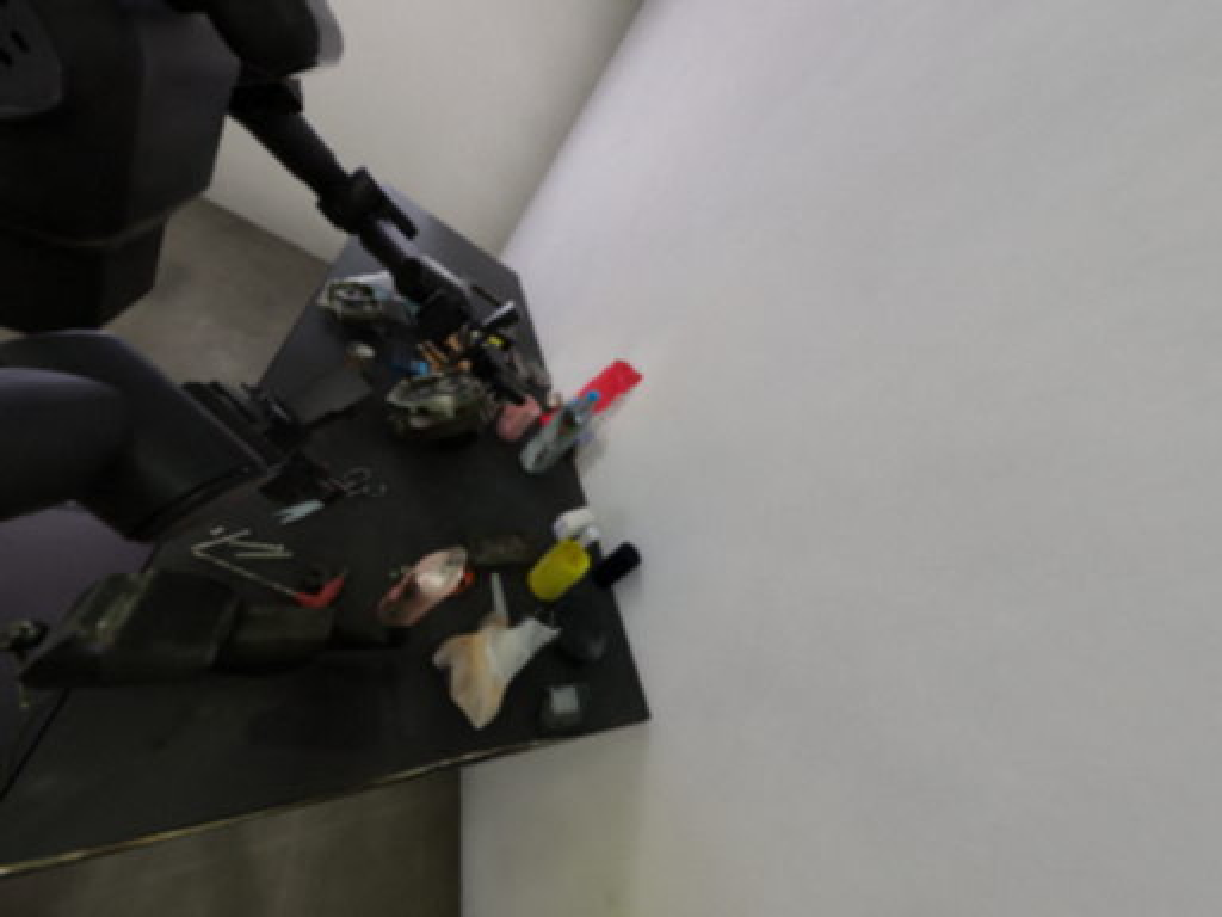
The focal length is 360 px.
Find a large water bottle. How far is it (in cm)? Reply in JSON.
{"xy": [571, 426], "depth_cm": 94.6}
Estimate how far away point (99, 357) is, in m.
0.211
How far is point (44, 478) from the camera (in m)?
0.174
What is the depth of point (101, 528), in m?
0.888
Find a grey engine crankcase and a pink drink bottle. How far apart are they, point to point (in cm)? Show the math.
Grey engine crankcase: at (454, 428), depth ≈ 80.4 cm
Pink drink bottle: at (411, 593), depth ≈ 49.1 cm
Gap in the image plane ≈ 26.1 cm
Depth gap = 80.4 - 49.1 = 31.3 cm
Distance = √(gap in the image plane² + depth gap²) = √(26.1² + 31.3²) = 40.8 cm
